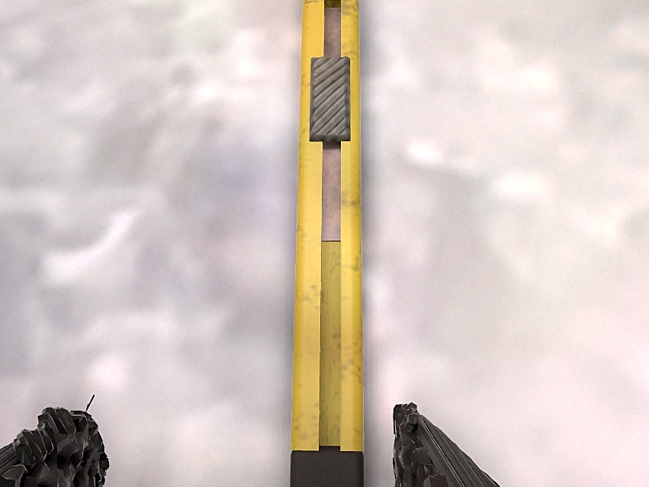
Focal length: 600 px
The distance from the camera to the surface at [339, 151] minus the distance to the surface at [54, 484] comes out to 6 centimetres.
Comparing how far the surface at [311, 115] and the yellow utility knife @ [337, 452] are from the camera, the farther is the surface at [311, 115].
Along the camera's viewing axis, the surface at [292, 415] is 11 centimetres out.
The depth of the surface at [301, 193] is 13 centimetres.
From the lens, the surface at [338, 166] is about 13 centimetres away.
